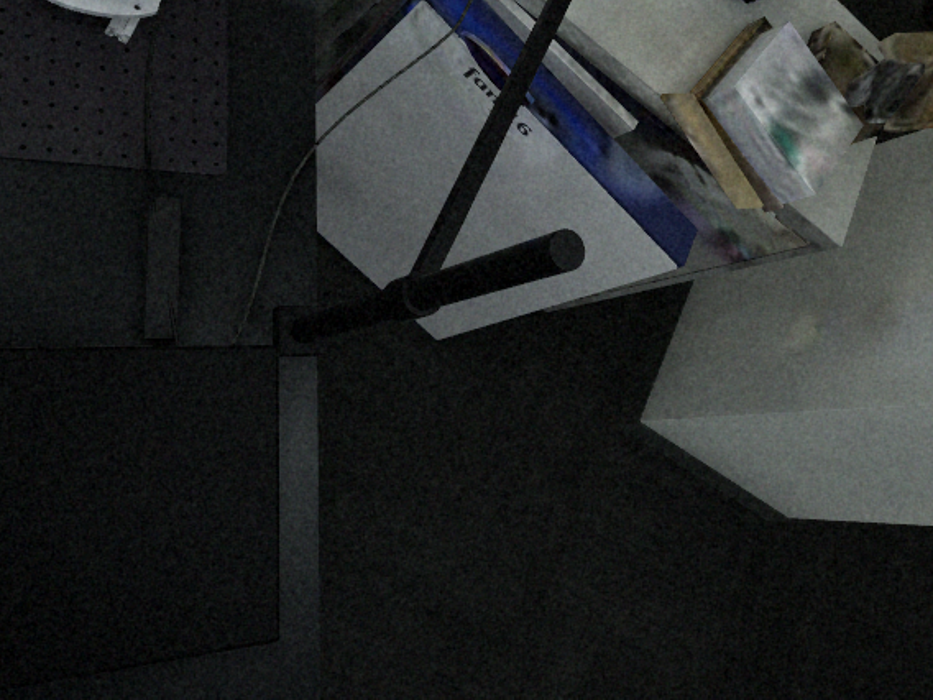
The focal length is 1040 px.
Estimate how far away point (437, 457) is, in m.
2.526
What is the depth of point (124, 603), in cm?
107.3
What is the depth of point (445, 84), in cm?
170.0
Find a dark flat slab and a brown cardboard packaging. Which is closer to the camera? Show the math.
Dark flat slab: pixel (89, 562), depth: about 106.2 cm
Brown cardboard packaging: pixel (744, 186), depth: about 177.1 cm
Depths: 106.2 < 177.1
Closer: dark flat slab
